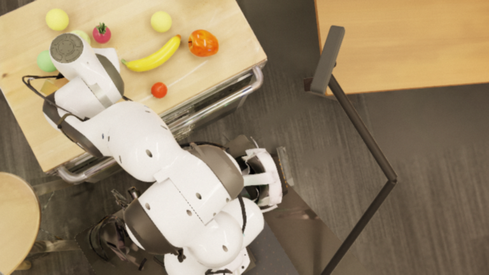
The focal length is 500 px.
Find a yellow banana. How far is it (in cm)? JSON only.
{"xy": [140, 65], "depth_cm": 138.5}
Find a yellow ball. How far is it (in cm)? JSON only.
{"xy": [58, 19], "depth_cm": 135.6}
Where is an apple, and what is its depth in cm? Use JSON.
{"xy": [202, 43], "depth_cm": 137.2}
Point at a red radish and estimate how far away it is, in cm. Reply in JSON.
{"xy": [104, 37], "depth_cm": 136.6}
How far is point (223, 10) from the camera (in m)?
1.470
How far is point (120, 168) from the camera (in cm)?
196.3
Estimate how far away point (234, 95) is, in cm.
146.0
